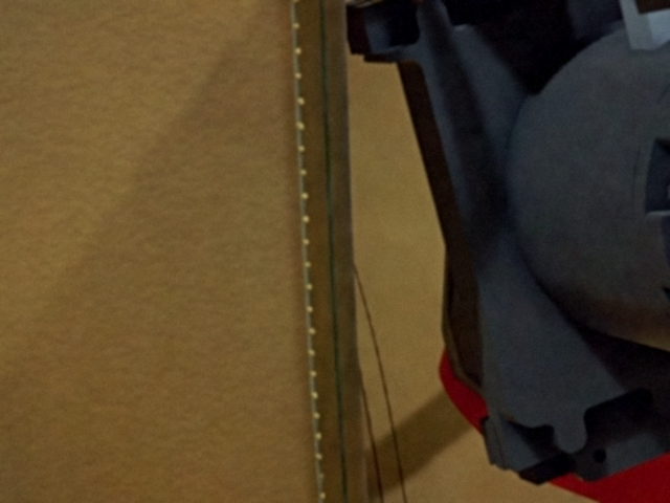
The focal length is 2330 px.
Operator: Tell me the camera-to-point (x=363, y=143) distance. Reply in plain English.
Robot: It's about 0.72 m away.
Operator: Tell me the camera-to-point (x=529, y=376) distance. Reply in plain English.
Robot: It's about 0.40 m away.
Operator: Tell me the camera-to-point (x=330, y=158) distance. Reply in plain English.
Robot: It's about 0.37 m away.
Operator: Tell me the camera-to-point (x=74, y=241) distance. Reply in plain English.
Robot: It's about 0.37 m away.
